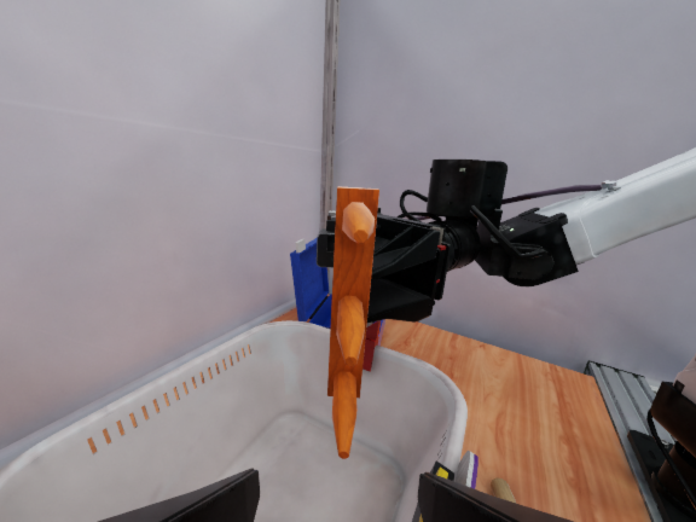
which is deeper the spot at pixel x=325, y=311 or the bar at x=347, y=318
the spot at pixel x=325, y=311
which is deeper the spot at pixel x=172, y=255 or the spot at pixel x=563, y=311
the spot at pixel x=563, y=311
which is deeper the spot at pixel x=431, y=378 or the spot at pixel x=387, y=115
the spot at pixel x=387, y=115
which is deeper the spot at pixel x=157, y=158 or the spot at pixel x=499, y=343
the spot at pixel x=499, y=343
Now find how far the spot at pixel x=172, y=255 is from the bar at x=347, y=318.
50.0cm
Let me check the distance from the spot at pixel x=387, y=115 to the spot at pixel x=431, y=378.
67.1cm
